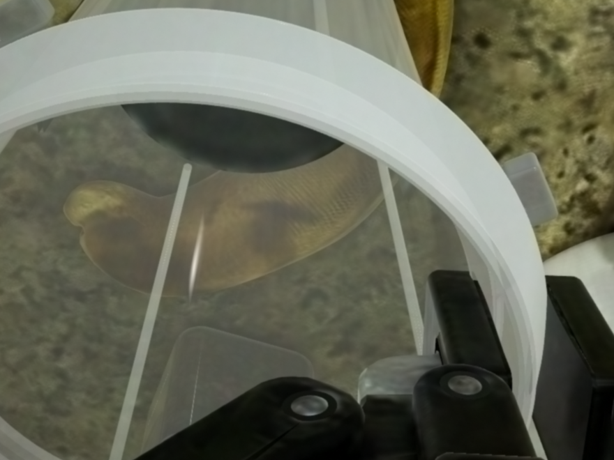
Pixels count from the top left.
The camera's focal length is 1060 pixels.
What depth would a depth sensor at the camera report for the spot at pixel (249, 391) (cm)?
The camera is 12.1 cm from the spot at pixel (249, 391).

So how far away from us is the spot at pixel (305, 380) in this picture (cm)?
12.3 cm, roughly.

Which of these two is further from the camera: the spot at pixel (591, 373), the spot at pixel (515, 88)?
The spot at pixel (515, 88) is farther.

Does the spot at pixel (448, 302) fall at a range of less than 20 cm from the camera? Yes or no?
Yes

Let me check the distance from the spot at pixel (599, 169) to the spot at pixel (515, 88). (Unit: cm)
Estimated: 4.5 cm.

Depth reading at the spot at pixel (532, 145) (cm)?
The spot at pixel (532, 145) sits about 36.3 cm away.

